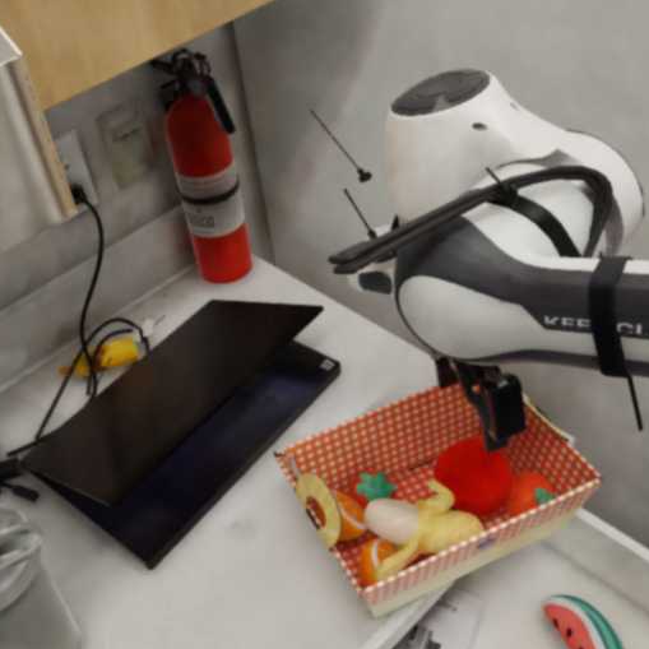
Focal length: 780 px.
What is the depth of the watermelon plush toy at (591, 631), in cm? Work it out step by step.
Physical size ≈ 5.0 cm
Endpoints: (568, 646), (608, 621)
Size in pixels = √((608 − 568)² + (646 − 621)²) = 47 px
Depth = focal length × physical size / size in pixels = 780 × 5.0 / 47 = 83.0 cm
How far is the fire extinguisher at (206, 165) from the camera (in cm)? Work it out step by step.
Physical size ≈ 8.4 cm
Endpoints: (174, 172), (234, 159)
Size in pixels = √((234 − 174)² + (172 − 159)²) = 61 px
Depth = focal length × physical size / size in pixels = 780 × 8.4 / 61 = 107.4 cm
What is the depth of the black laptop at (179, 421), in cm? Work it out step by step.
Physical size ≈ 36.0 cm
Endpoints: (83, 518), (296, 304)
Size in pixels = √((296 − 83)² + (518 − 304)²) = 302 px
Depth = focal length × physical size / size in pixels = 780 × 36.0 / 302 = 93.0 cm
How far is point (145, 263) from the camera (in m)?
1.175
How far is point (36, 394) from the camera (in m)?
1.073
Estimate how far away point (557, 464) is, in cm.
78.9
